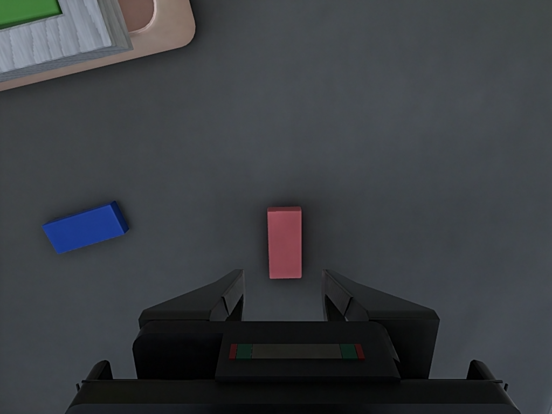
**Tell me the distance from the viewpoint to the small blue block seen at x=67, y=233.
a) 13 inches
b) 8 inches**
b) 8 inches

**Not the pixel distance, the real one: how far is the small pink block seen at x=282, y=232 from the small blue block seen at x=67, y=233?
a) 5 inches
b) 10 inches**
a) 5 inches

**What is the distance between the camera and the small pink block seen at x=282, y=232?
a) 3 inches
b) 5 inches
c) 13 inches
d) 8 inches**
d) 8 inches

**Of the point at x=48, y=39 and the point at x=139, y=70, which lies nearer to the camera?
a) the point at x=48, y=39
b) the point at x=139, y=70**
a) the point at x=48, y=39

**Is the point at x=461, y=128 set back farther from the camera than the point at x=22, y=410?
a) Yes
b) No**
b) No

